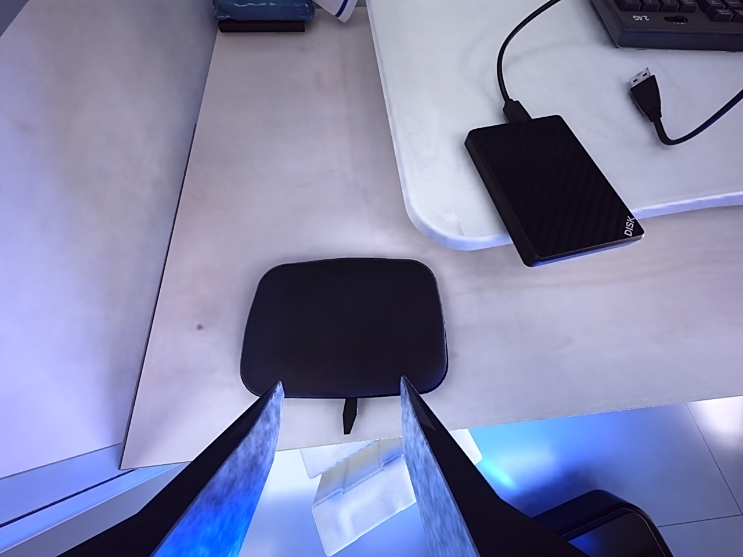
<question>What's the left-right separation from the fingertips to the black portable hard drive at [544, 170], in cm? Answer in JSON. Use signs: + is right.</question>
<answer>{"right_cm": 14.2}</answer>
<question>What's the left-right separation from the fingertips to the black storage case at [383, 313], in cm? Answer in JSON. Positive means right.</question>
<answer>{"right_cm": 2.5}</answer>
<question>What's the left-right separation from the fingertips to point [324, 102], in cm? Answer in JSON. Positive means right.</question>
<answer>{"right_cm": -3.7}</answer>
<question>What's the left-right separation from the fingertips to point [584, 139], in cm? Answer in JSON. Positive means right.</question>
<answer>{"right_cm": 19.9}</answer>
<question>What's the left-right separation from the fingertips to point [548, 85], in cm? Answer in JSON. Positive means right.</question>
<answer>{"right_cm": 18.7}</answer>
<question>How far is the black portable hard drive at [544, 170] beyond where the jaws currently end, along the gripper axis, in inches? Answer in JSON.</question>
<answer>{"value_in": 4.2}</answer>
